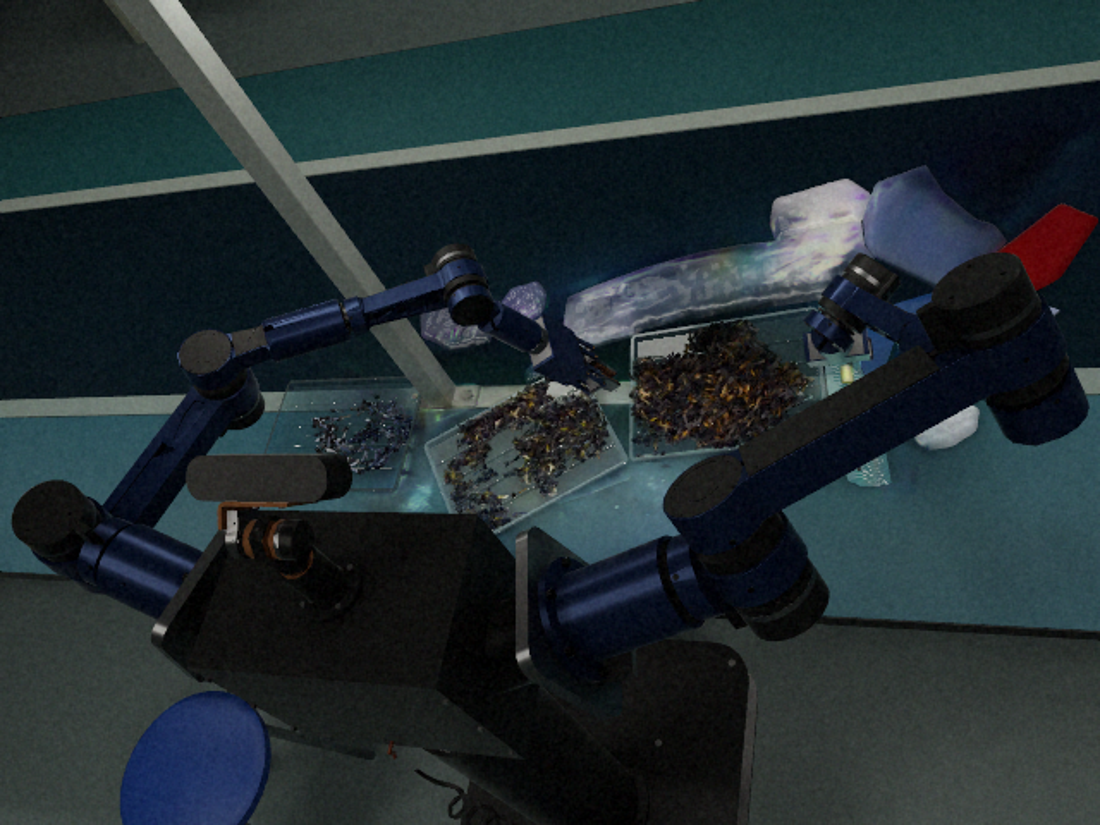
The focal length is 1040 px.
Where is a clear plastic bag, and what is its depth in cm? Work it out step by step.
Pixel: (825, 220)
Endpoints: (563, 318), (862, 229)
Apparent size = √((862 − 563)² + (318 − 229)²) = 312 px
Real size ≈ 53.9 cm
Distance = focal length × real size ÷ apparent size = 1040 × 53.9 ÷ 312 = 179.7 cm
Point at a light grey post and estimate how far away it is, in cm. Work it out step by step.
Pixel: (207, 74)
Endpoints: (235, 157), (271, 129)
Apparent size = √((271 − 235)² + (157 − 129)²) = 46 px
Real size ≈ 6.0 cm
Distance = focal length × real size ÷ apparent size = 1040 × 6.0 ÷ 46 = 135.7 cm
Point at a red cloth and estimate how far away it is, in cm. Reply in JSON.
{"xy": [1052, 243], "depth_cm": 163.5}
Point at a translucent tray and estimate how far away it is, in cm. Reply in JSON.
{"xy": [501, 444], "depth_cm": 179.1}
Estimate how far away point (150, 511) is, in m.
1.358
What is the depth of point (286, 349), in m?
1.389
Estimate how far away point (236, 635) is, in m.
1.067
